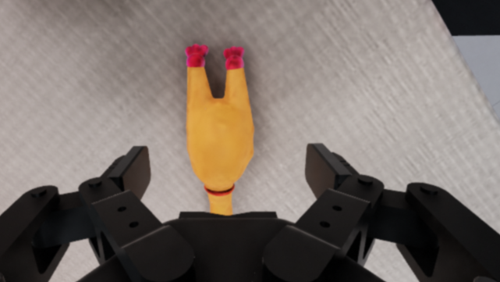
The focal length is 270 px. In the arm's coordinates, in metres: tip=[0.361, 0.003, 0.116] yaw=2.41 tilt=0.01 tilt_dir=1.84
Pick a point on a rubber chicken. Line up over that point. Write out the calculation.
Rubber chicken: pixel (208, 138)
Spot straight below the gripper: (226, 142)
Gap right in the picture ≈ -0.011 m
Gap up in the picture ≈ 0.002 m
Picture right, in the arm's axes = (cos(yaw), sin(yaw)) = (cos(2.41), sin(2.41)) = (-0.744, 0.668)
Picture up, in the arm's axes = (-sin(yaw), cos(yaw)) = (-0.668, -0.744)
Move = gap right · picture right + gap up · picture up = -0.011 · (-0.744, 0.668) + 0.002 · (-0.668, -0.744) = (0.007, -0.009) m
Target = tip + move = (0.361, 0.003) + (0.007, -0.009) = (0.368, -0.006) m
Distance to move = √(0.007² + (-0.009)²) = 0.011 m
Lined up already (within 0.02 m)? 0.011 < 0.02, so yes
